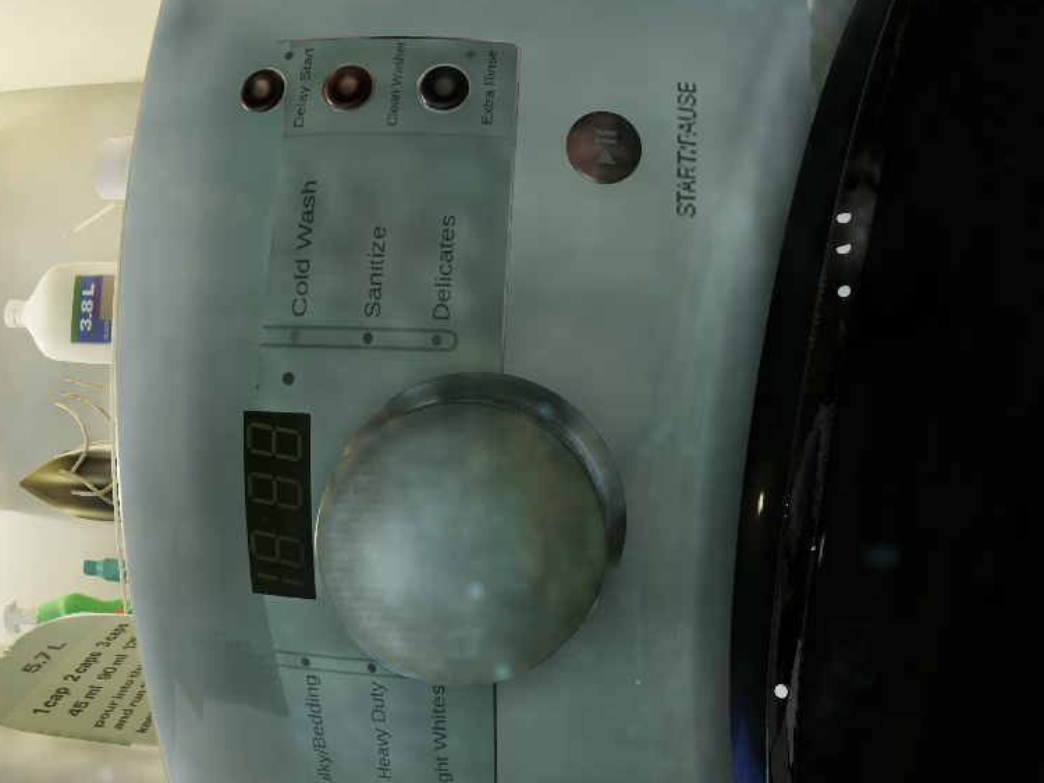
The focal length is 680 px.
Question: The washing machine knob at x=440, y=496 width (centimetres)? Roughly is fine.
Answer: 5 cm.

